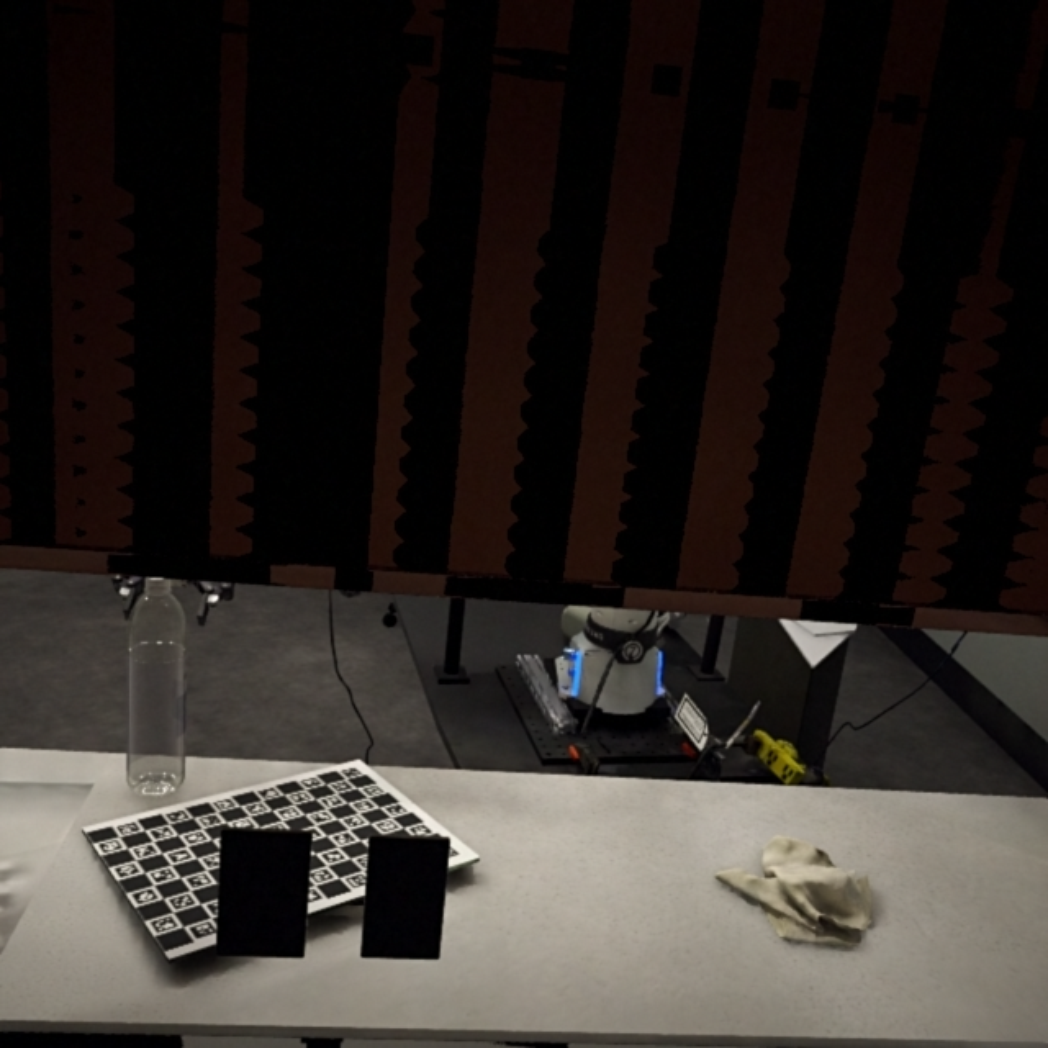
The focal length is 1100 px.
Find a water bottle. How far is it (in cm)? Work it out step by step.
Location: (161, 678)
Edge pixels: (157, 592), (157, 795)
Apparent size = 795 - 592 = 203 px
Real size: about 26.7 cm
Distance = focal length * real size / apparent size = 1100 * 26.7 / 203 = 144.7 cm
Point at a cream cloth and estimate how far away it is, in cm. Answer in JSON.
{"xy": [832, 907], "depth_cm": 131.6}
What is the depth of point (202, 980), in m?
1.107
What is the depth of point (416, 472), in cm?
78.0
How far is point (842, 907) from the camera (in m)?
1.312
